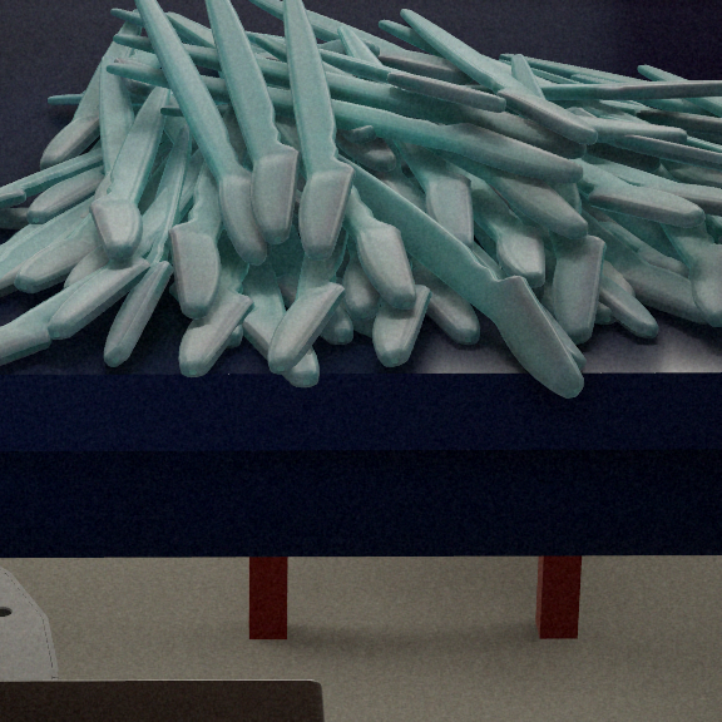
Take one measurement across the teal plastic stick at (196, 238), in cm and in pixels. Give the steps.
Real span ≈ 1.3 cm
Edges: (168, 237), (217, 240)
Span in the image = sqrt((217 - 168)^2 + (240 - 237)^2) = 49 px
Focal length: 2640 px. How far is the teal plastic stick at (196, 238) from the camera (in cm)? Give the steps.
Distance from the camera = focal length * real span / span in the image = 2640 * 1.3 / 49 = 70.0 cm
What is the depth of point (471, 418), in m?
0.637
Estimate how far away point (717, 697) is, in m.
2.005
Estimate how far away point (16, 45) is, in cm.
91.5
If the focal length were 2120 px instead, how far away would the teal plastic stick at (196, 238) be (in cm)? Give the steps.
Distance from the camera = focal length * real span / span in the image = 2120 * 1.3 / 49 = 56.2 cm
